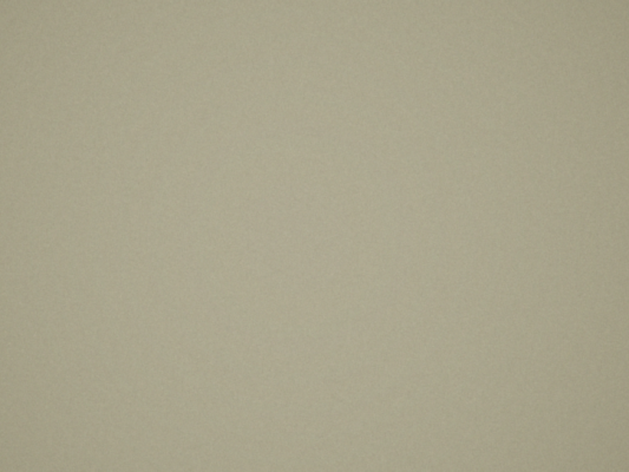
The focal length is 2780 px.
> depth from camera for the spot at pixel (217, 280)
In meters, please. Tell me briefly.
The depth is 0.465 m.
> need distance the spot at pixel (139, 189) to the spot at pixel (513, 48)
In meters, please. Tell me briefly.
Just about 0.077 m.
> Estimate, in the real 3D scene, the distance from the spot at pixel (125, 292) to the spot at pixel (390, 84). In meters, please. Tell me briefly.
My estimate is 0.073 m.
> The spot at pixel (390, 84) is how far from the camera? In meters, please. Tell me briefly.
Close to 0.426 m.
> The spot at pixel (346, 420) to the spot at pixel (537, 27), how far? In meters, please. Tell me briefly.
0.094 m
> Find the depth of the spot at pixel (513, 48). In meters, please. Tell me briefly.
It's 0.413 m away.
